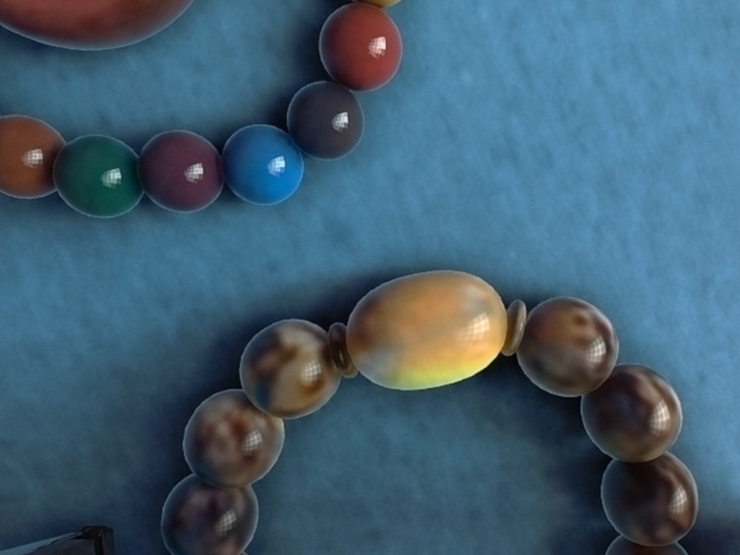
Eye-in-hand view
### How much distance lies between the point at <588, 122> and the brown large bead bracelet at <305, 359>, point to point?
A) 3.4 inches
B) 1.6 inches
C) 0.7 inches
B

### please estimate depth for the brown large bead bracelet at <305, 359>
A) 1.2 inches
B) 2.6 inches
B

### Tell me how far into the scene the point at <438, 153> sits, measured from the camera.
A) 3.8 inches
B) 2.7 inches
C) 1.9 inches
B

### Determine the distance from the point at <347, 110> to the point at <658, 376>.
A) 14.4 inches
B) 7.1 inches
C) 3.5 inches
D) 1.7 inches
D

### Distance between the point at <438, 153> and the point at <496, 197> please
0.3 inches

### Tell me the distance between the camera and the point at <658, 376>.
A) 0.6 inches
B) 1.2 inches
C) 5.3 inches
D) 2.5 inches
D

